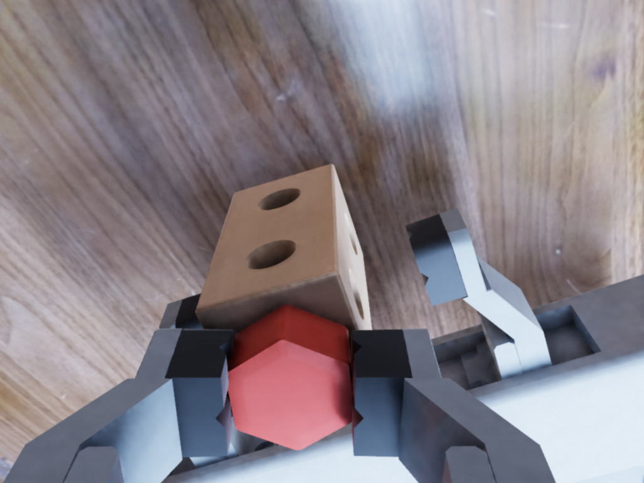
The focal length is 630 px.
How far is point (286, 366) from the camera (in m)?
0.11
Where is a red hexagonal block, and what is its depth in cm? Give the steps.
Location: (310, 380)
Edges: (283, 305), (295, 450)
Apparent span = √((295 − 283)² + (450 − 305)²) = 145 px
True span ≈ 2.8 cm
Depth = focal length × true span ÷ apparent span = 630 × 2.8 ÷ 145 = 12.2 cm
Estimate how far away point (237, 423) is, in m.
0.12
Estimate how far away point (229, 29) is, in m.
0.27
